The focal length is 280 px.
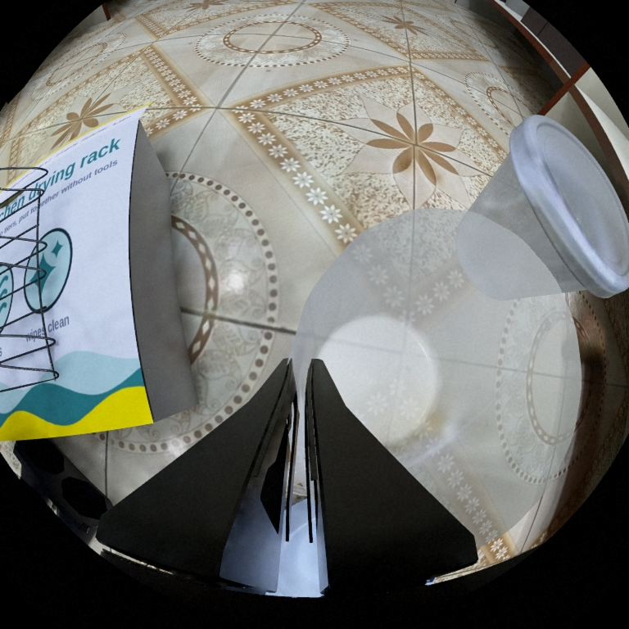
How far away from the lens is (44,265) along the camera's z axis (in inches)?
5.46

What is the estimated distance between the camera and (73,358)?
0.432 ft

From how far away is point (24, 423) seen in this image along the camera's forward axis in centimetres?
11.6

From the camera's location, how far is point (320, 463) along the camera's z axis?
0.148 feet

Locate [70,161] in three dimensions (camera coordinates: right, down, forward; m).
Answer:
(-0.216, -0.135, 0.154)

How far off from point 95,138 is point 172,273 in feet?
0.508

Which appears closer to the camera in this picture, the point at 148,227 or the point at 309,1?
the point at 148,227

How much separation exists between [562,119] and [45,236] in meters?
0.771

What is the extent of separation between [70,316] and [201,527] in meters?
0.184

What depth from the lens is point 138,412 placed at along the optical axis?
0.434ft

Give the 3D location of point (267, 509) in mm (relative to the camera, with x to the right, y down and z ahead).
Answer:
(-14, 60, 71)

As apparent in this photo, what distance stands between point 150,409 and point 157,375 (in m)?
0.028

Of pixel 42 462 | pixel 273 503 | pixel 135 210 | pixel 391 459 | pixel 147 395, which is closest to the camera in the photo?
pixel 391 459

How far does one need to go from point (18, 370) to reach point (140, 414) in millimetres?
124

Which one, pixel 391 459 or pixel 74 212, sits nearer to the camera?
pixel 391 459

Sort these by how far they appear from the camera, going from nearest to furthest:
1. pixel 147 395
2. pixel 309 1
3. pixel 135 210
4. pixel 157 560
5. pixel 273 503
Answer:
pixel 157 560 < pixel 273 503 < pixel 147 395 < pixel 135 210 < pixel 309 1

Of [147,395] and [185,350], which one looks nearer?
[147,395]

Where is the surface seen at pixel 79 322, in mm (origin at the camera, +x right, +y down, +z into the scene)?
(-152, 5, 136)

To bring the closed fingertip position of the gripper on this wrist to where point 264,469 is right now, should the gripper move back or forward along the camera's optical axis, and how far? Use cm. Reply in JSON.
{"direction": "back", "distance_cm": 5.6}

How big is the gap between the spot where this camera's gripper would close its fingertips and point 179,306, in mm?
190

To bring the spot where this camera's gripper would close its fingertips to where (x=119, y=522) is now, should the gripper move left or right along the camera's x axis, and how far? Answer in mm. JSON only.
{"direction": "left", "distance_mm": 23}

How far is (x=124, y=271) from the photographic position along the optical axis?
145 millimetres

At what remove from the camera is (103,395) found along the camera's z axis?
13.1 cm

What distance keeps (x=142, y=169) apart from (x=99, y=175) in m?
0.039

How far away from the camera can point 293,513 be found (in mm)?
189

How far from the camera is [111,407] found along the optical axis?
13.0cm

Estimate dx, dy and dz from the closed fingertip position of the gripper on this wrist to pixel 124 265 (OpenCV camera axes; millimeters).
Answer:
(-113, -52, 44)
